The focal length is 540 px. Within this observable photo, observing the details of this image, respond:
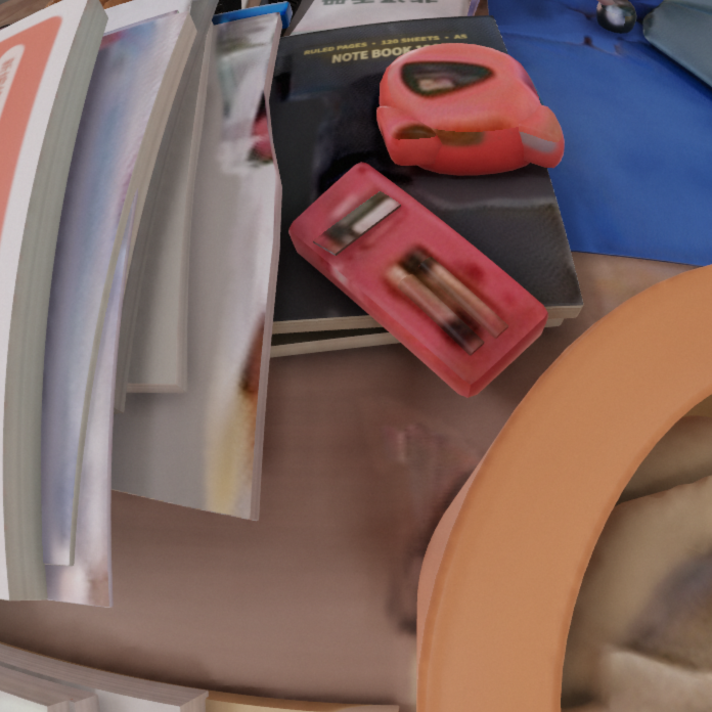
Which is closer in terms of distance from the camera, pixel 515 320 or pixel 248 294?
pixel 248 294

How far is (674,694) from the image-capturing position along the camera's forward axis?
6.9 cm

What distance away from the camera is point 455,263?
7.67 inches

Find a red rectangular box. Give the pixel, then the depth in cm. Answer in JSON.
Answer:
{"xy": [460, 335], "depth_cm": 18.3}

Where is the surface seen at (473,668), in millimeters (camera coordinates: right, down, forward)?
(16, 41, 61)

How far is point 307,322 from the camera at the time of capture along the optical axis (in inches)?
8.80

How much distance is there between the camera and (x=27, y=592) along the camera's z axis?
9.7 centimetres

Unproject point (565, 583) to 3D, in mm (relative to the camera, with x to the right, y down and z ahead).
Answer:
(29, 31, 65)

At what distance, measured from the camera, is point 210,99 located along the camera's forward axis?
0.21 meters

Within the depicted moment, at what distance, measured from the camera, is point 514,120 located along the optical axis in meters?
0.21

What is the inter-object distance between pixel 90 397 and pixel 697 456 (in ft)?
0.47

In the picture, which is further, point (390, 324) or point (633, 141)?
point (633, 141)

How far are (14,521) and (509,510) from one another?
102 millimetres

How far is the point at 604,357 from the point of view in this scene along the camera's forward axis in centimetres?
7.4

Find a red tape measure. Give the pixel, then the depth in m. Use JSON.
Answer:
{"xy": [434, 127], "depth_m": 0.211}

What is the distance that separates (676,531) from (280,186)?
16.3 centimetres

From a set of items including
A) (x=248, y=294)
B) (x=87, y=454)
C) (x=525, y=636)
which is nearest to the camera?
(x=525, y=636)

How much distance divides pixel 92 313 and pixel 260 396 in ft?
0.18

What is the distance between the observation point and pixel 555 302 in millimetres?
208
